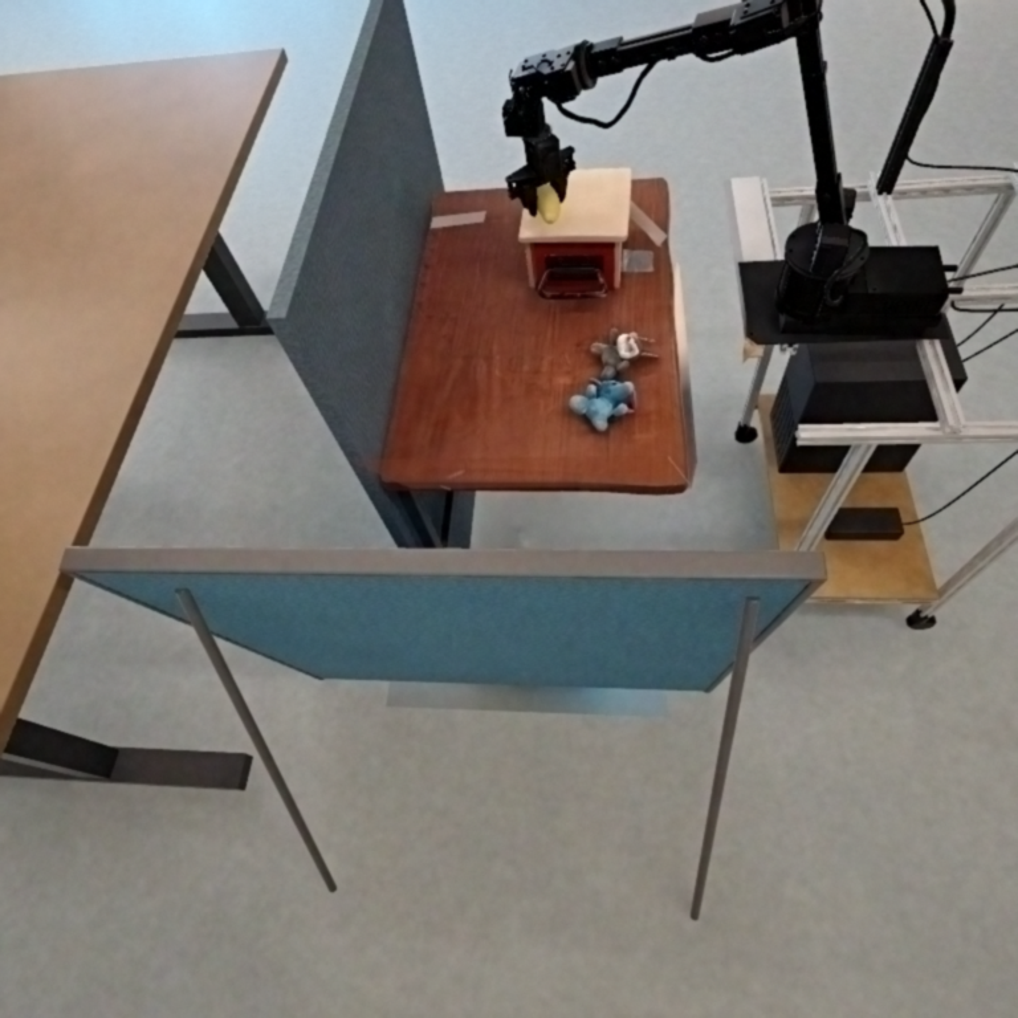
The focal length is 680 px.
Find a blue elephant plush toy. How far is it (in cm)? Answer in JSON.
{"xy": [609, 391], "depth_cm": 88.5}
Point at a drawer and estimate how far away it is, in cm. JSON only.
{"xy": [579, 272], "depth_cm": 98.4}
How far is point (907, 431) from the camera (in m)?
0.86
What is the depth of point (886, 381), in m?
1.18
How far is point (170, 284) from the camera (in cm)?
113.5
